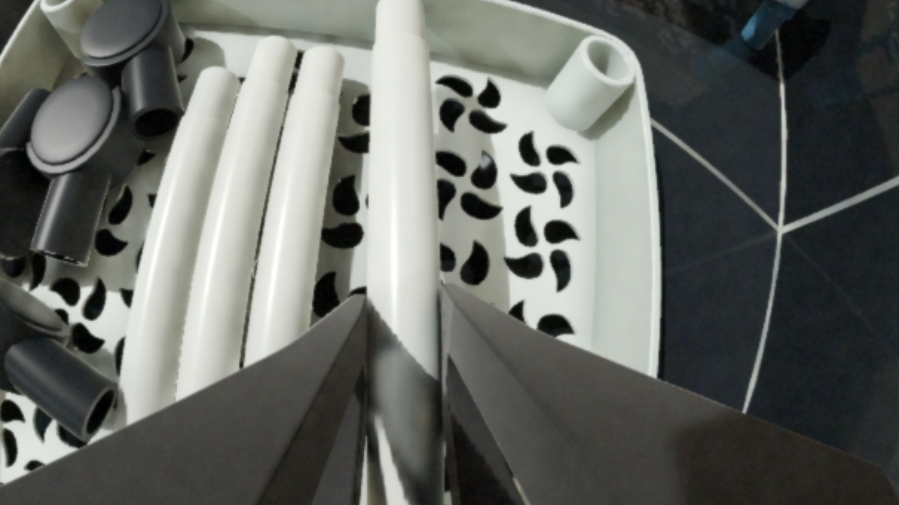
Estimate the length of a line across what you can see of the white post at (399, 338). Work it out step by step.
Actual span ≈ 1.4 cm
Endpoints: (367, 338), (440, 338)
Apparent span = 440 - 367 = 73 px
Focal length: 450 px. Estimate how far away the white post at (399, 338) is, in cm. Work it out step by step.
Distance = focal length × actual span / apparent span = 450 × 1.4 / 73 = 8.6 cm
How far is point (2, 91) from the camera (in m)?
0.10
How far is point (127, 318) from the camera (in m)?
0.11
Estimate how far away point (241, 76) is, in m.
0.13
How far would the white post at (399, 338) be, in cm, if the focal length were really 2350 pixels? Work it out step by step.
Distance = focal length × actual span / apparent span = 2350 × 1.4 / 73 = 45.1 cm
